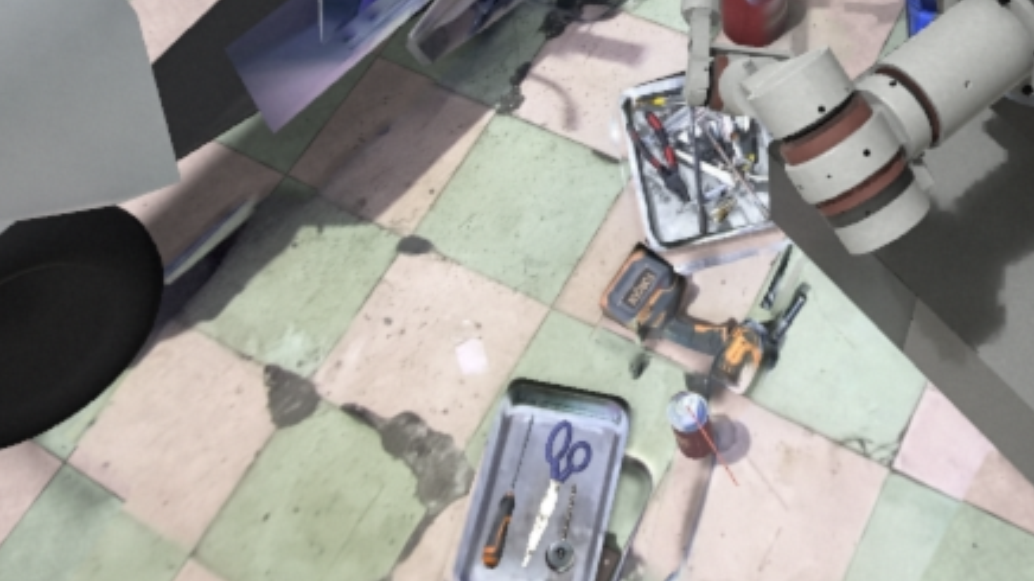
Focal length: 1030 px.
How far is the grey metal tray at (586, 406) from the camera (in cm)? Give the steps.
Physical size ≈ 21.4 cm
Edges: (472, 481), (609, 513)
Apparent size = √((609 − 472)² + (513 − 481)²) = 141 px
Depth = focal length × physical size / apparent size = 1030 × 21.4 / 141 = 156.3 cm
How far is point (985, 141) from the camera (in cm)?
132.2
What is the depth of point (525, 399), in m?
1.624
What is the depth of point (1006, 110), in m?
1.102
